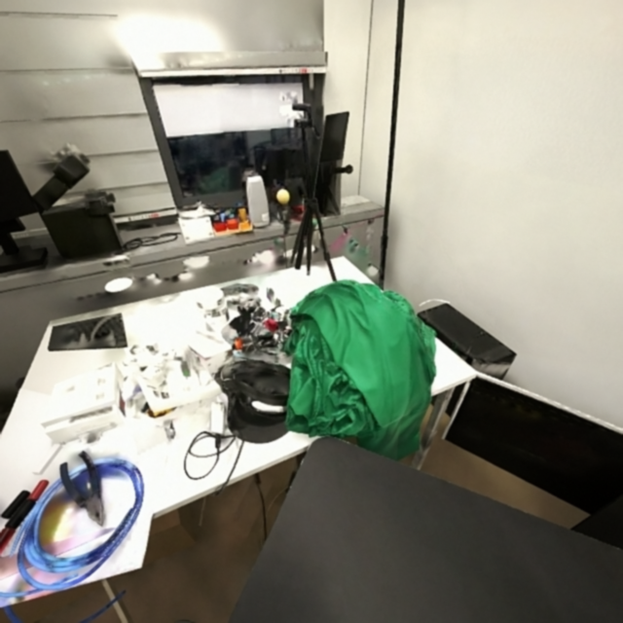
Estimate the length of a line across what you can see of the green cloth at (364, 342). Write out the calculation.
Real size ≈ 40.7 cm
Opposite edges: (340, 438), (378, 287)
Size in the image = √((378 - 340)² + (438 - 287)²) = 156 px
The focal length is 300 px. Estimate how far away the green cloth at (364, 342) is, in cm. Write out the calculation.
Distance = focal length · real size / size in the image = 300 · 40.7 / 156 = 78.3 cm
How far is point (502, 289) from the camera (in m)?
1.378
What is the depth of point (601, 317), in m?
1.070
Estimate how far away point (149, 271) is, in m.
1.460
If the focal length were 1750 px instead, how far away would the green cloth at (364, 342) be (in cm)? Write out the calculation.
Distance = focal length · real size / size in the image = 1750 · 40.7 / 156 = 456.6 cm
